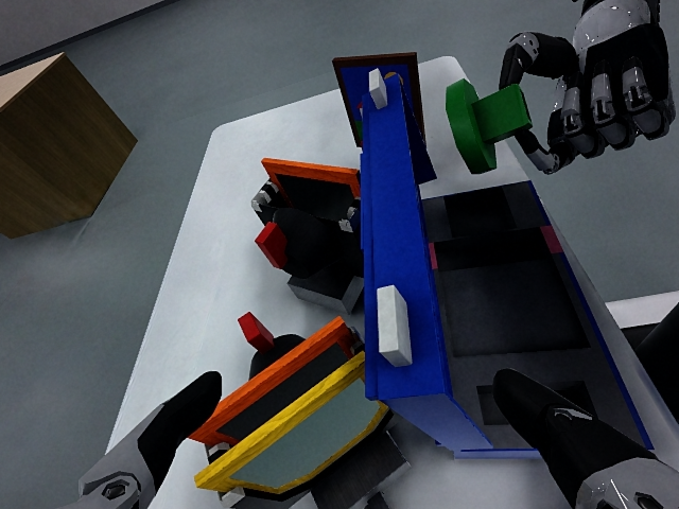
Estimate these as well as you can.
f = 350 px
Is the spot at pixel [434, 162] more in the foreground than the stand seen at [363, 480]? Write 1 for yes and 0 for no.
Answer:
0
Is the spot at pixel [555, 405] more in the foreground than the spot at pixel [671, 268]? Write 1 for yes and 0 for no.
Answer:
1
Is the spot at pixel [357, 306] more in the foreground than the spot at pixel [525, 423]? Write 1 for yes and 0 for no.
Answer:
0
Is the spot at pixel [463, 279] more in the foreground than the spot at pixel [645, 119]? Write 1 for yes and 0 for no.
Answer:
0
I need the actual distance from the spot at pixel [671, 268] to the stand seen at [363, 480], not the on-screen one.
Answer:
Best guess: 134.0 centimetres.
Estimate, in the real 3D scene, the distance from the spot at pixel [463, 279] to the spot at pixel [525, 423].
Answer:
Just about 31.8 centimetres.
